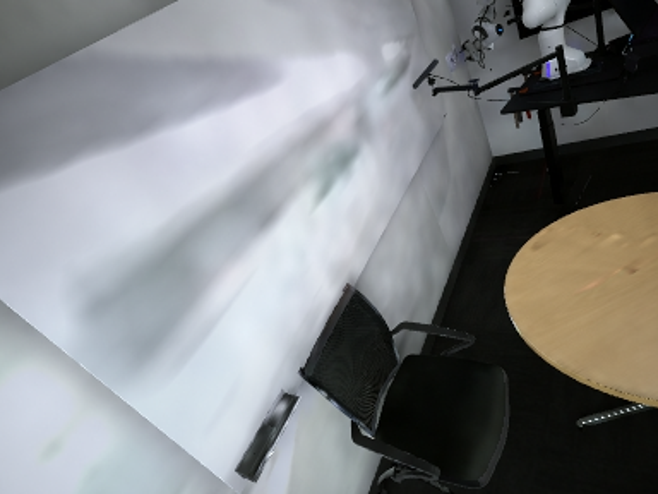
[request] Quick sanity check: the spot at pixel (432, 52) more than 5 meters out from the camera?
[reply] nope
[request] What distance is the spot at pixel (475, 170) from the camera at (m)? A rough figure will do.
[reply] Maybe 3.2 meters.
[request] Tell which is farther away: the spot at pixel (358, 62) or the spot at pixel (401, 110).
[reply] It would be the spot at pixel (401, 110).
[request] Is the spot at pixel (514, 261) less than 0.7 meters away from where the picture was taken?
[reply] nope
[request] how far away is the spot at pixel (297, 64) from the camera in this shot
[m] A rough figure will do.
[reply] Roughly 1.5 meters.
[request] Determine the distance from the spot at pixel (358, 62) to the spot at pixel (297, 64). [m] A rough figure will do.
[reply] I'd say 0.5 meters.
